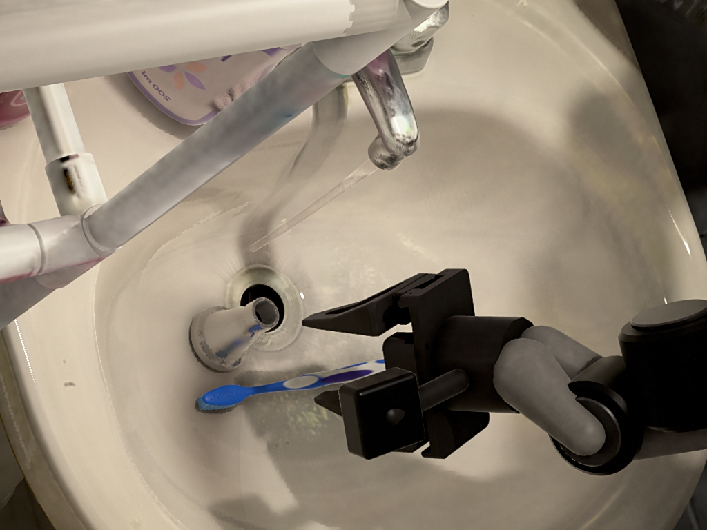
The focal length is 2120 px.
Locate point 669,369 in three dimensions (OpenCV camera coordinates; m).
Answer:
(0.173, 0.057, 1.160)

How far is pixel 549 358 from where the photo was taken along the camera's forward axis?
121.8 centimetres

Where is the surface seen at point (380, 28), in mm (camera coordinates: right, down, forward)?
(8, -67, 596)

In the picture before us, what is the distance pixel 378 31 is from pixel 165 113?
65.5 centimetres

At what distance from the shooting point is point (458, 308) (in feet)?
4.18

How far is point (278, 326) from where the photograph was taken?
1427 millimetres

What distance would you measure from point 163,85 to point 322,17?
2.135 feet

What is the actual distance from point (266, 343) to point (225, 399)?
7.0 centimetres

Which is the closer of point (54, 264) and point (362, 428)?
point (54, 264)

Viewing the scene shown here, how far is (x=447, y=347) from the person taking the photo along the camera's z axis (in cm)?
124.2

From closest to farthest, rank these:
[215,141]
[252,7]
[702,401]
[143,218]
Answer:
[252,7] < [215,141] < [143,218] < [702,401]

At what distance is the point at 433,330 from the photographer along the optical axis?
1.25 m

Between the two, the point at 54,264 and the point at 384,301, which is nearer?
the point at 54,264

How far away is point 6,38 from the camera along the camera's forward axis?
52.3cm

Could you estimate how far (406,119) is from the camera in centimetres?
125.7

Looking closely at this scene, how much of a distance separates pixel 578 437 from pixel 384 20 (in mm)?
629

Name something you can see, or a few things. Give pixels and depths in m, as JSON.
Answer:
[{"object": "blue toothbrush", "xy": [366, 368], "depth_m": 1.416}]

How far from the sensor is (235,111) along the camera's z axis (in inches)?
26.65
